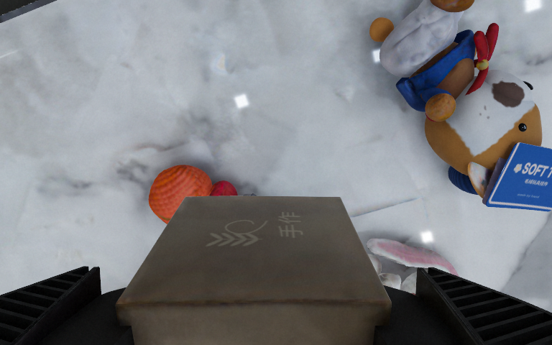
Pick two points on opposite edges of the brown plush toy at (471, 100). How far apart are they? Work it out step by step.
Physical size ≈ 13.5 cm
Endpoints: (418, 6), (533, 209)
Size in pixels = √((533 − 418)² + (209 − 6)²) = 233 px
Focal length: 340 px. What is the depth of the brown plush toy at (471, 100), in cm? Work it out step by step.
Depth = focal length × physical size / size in pixels = 340 × 13.5 / 233 = 19.7 cm
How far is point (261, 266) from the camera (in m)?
0.081
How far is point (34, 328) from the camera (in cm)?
6.3
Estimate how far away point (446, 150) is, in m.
0.199
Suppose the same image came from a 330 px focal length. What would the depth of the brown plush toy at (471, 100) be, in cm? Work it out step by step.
Depth = focal length × physical size / size in pixels = 330 × 13.5 / 233 = 19.1 cm
